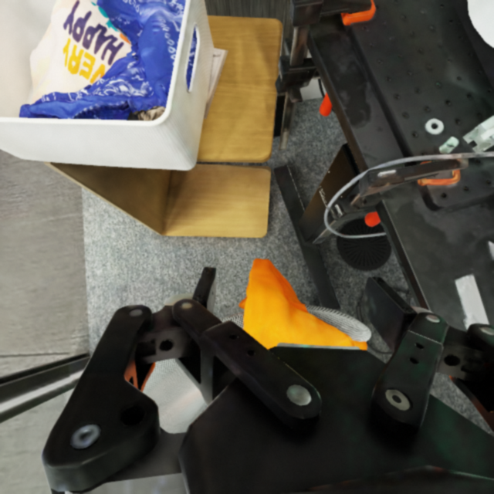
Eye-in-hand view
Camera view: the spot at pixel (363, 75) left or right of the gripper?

right

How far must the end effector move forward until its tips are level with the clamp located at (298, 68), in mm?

315

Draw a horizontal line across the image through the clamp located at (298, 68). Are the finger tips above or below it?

below

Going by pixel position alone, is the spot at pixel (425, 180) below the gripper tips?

no

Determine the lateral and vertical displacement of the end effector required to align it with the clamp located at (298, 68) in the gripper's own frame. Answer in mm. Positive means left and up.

-50, 178

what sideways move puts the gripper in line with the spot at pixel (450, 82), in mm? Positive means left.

-210

